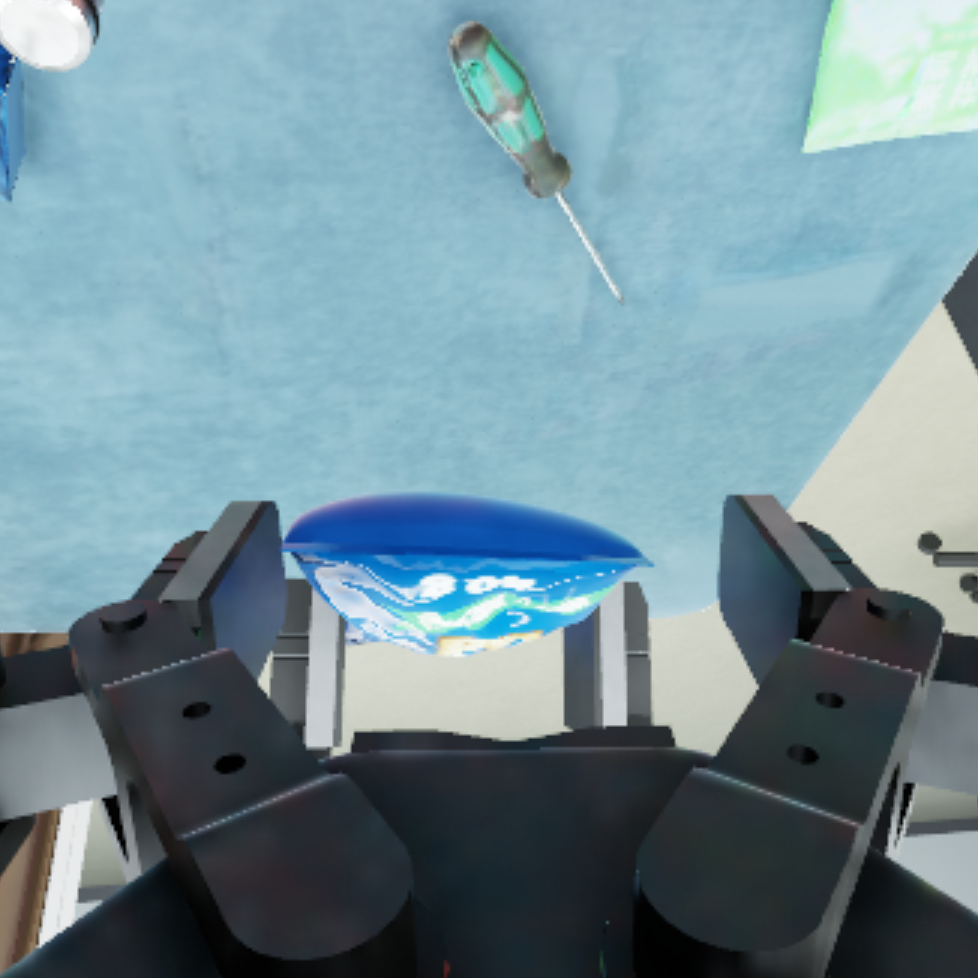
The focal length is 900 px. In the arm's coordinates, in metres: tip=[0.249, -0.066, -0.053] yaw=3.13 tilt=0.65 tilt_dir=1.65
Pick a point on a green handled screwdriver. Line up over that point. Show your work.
Green handled screwdriver: at (484, 91)
Spot straight below the gripper: (497, 498)
Error right in the image ~ 0.016 m
Error up in the image ~ -0.082 m (measured parallel to the ground, though from here the point appears above the landing spot)
Image right, in the arm's axes = (cos(yaw), sin(yaw)) = (cos(3.13), sin(3.13)) = (-1.000, 0.012)
Image up, in the arm's axes = (-sin(yaw), cos(yaw)) = (-0.012, -1.000)
Move = error right * image right + error up * image up = 0.016 * (-1.000, 0.012) + (-0.082) * (-0.012, -1.000) = (-0.015, 0.082) m
Target = tip + move = (0.249, -0.066) + (-0.015, 0.082) = (0.234, 0.016) m
Length of the move = sqrt((-0.015)**2 + 0.082**2) = 0.083 m
Already lined up (within 0.02 m)? 0.083 >= 0.02, so no
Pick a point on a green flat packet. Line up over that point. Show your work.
Green flat packet: at (973, 4)
Spot straight below the gripper: (497, 498)
Error right in the image ~ 0.217 m
Error up in the image ~ -0.065 m (measured parallel to the ground, though from here the point appears above the landing spot)
Image right, in the arm's axes = (cos(yaw), sin(yaw)) = (cos(3.13), sin(3.13)) = (-1.000, 0.012)
Image up, in the arm's axes = (-sin(yaw), cos(yaw)) = (-0.012, -1.000)
Move = error right * image right + error up * image up = 0.217 * (-1.000, 0.012) + (-0.065) * (-0.012, -1.000) = (-0.216, 0.068) m
Target = tip + move = (0.249, -0.066) + (-0.216, 0.068) = (0.033, 0.002) m
Length of the move = sqrt((-0.216)**2 + 0.068**2) = 0.226 m
Already lined up (within 0.02 m)? 0.226 >= 0.02, so no
